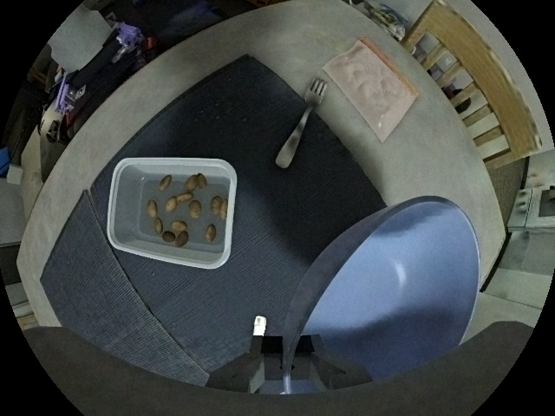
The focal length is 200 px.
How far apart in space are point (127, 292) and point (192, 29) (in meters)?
0.500

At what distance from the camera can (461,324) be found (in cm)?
8.4

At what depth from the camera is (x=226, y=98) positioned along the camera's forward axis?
0.743 feet

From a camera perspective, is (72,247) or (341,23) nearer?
(72,247)

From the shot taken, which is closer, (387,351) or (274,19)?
(387,351)

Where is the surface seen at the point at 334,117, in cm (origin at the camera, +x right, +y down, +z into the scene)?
(7.5, -12.0, 23.3)

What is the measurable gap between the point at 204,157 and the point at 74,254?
0.303m

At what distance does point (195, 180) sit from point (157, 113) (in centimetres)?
13.7

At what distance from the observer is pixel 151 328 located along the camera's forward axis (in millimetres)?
202

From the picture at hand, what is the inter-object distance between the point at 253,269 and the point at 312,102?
22.2 centimetres

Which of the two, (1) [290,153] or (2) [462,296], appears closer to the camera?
(2) [462,296]

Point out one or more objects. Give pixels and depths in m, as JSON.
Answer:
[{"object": "chair", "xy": [446, 78], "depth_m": 0.275}, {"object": "fork", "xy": [289, 147], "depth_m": 0.208}]

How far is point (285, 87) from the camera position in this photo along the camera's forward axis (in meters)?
0.231

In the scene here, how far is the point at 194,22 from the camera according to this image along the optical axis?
0.262 metres

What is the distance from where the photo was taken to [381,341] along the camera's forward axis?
4.99 inches

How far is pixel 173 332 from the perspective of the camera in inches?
7.97

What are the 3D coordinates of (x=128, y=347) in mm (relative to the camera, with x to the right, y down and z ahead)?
(-245, 231, 196)

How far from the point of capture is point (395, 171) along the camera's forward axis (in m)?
0.232
